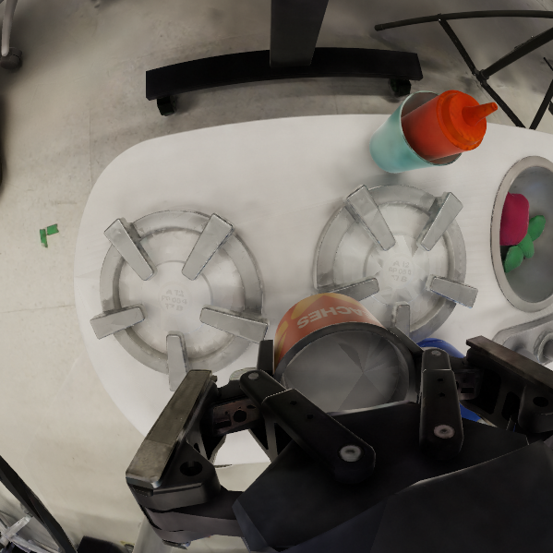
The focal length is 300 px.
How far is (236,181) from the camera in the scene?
0.213 meters

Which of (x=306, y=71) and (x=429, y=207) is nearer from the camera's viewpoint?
(x=429, y=207)

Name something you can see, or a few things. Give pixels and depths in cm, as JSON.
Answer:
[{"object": "office chair", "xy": [8, 61], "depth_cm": 47.9}, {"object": "orange bottle", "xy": [447, 130], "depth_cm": 12.4}]

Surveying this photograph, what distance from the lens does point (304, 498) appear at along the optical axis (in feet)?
0.184

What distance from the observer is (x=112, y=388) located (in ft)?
0.789

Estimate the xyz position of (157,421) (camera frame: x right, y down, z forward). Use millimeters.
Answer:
(-36, 43, 79)

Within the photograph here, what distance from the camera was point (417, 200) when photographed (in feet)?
0.682

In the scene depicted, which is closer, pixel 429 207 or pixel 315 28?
pixel 429 207

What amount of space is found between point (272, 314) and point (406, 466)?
0.175 meters

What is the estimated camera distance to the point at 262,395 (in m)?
0.099

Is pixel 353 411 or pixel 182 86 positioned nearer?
pixel 353 411

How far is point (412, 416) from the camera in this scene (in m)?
0.081

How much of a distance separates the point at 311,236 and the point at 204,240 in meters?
0.078

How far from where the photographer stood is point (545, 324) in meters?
0.230

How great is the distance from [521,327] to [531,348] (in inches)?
1.16

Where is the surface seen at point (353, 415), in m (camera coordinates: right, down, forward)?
(0.024, 0.045, 0.088)

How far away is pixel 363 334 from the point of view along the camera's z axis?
12.9 centimetres

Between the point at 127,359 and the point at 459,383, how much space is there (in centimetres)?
24.4
